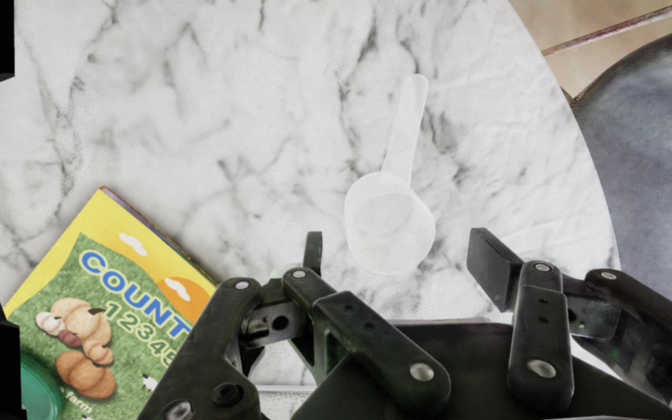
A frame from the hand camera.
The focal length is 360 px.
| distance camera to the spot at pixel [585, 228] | 0.24 m |
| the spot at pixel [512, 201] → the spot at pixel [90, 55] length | 0.27 m |
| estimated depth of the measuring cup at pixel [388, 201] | 0.23 m |
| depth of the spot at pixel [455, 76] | 0.21 m |
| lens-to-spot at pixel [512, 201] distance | 0.23 m |
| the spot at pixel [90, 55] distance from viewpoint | 0.20 m |
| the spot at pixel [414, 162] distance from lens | 0.22 m |
